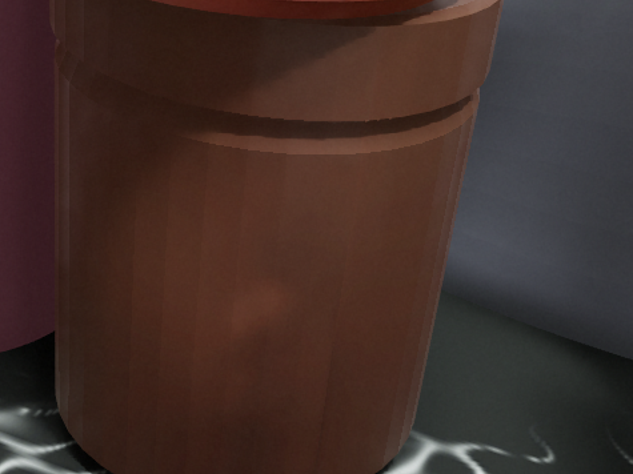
From where the camera is, is the surface at x=169, y=101 the more distant one compared to the surface at x=628, y=100?
Answer: No.
From where the camera is, is the surface at x=287, y=424 the more distant one compared to the surface at x=396, y=43?
Answer: Yes.
Checking: how far is the surface at x=415, y=71 from my camera right now? Tell me briefly.
Answer: About 16.6 cm.
Quick one: depth of the surface at x=204, y=369? Tell me briefly.
Answer: Roughly 18.7 cm.
What's the camera depth reading for the surface at x=207, y=244? Tell me briefly.
Answer: Roughly 17.5 cm.
dist the surface at x=169, y=101 to the surface at x=415, y=71? Tell me briefly.
Answer: About 3.7 cm.
